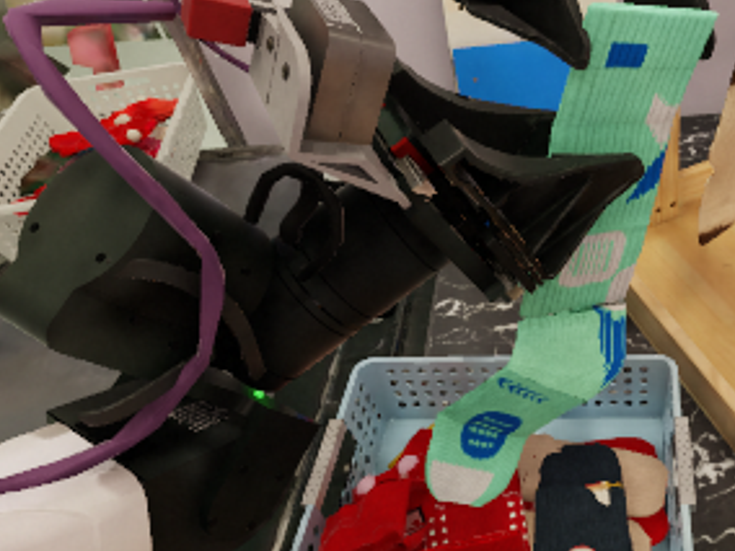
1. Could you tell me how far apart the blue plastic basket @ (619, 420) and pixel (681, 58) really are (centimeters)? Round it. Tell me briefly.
The 3D distance between the blue plastic basket @ (619, 420) and pixel (681, 58) comes to 40 centimetres.
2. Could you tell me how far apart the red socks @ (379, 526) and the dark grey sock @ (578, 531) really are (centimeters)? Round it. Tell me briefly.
The 3D distance between the red socks @ (379, 526) and the dark grey sock @ (578, 531) comes to 15 centimetres.
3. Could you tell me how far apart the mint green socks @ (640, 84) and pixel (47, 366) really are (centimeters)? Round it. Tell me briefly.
The 3D distance between the mint green socks @ (640, 84) and pixel (47, 366) comes to 77 centimetres.
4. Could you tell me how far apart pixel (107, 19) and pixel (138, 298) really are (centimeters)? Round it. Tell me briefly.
The 3D distance between pixel (107, 19) and pixel (138, 298) comes to 9 centimetres.
